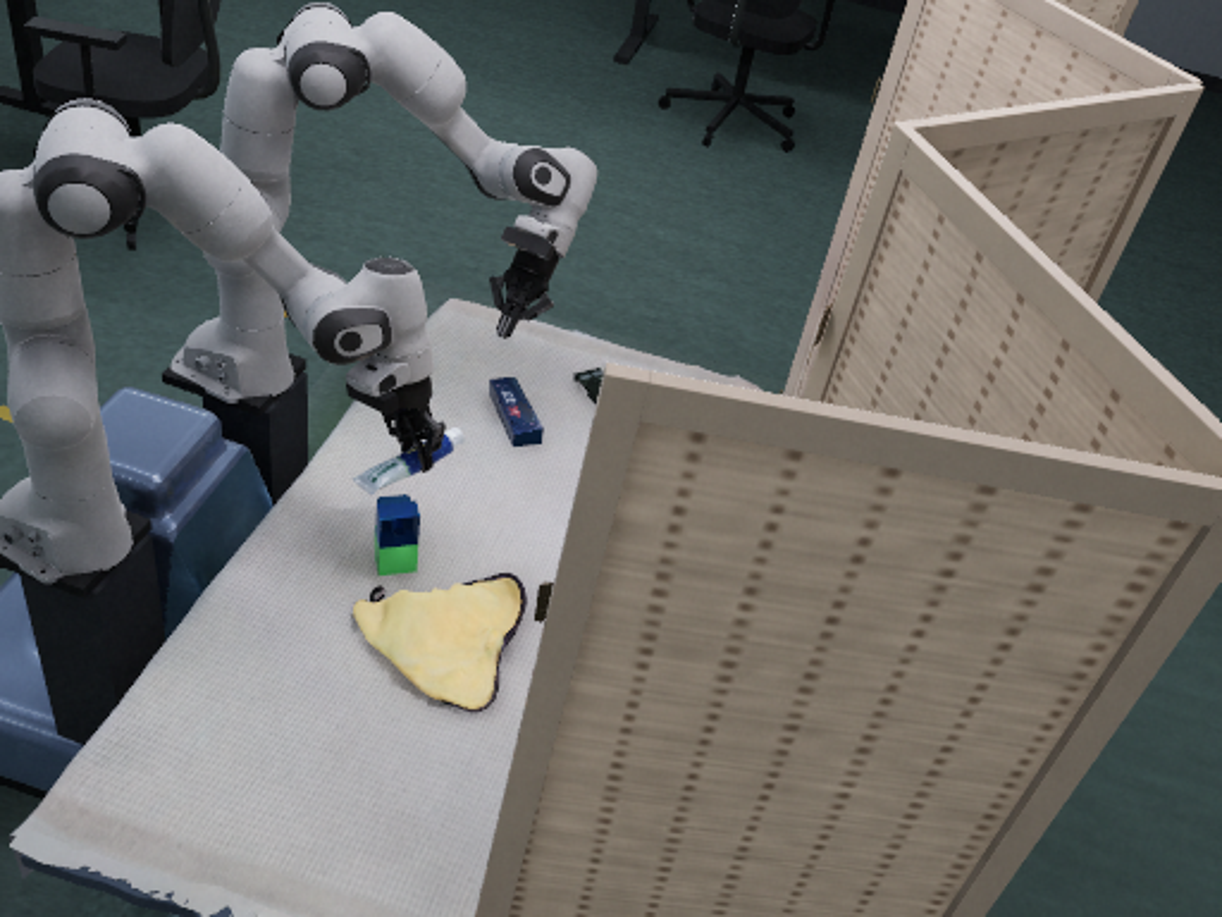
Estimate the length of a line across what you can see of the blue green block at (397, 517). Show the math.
True size ≈ 8.5 cm
Edges: (397, 494), (397, 546)
Size in the image = 546 − 494 = 52 px
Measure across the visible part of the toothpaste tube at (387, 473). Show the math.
True size ≈ 10.3 cm
Edges: (358, 487), (419, 458)
Size in the image = √((419 − 358)² + (487 − 458)²) = 68 px
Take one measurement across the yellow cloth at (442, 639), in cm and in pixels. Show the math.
True size ≈ 17.5 cm
Edges: (437, 589), (449, 703)
Size in the image = √((449 − 437)² + (703 − 589)²) = 115 px
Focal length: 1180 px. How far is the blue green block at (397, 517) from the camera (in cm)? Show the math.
Depth = focal length × true size ÷ size in the image = 1180 × 8.5 ÷ 52 = 192.9 cm
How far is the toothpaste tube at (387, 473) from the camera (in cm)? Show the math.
Depth = focal length × true size ÷ size in the image = 1180 × 10.3 ÷ 68 = 178.7 cm
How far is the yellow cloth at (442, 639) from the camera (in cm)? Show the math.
Depth = focal length × true size ÷ size in the image = 1180 × 17.5 ÷ 115 = 179.6 cm
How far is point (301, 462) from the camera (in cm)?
239.6
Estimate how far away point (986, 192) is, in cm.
131.9
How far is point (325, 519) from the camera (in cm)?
198.7
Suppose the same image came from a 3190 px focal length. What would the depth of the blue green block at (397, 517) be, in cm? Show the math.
Depth = focal length × true size ÷ size in the image = 3190 × 8.5 ÷ 52 = 521.4 cm
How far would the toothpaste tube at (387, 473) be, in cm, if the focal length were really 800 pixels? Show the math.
Depth = focal length × true size ÷ size in the image = 800 × 10.3 ÷ 68 = 121.2 cm
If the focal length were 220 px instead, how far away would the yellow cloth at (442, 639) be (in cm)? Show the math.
Depth = focal length × true size ÷ size in the image = 220 × 17.5 ÷ 115 = 33.5 cm
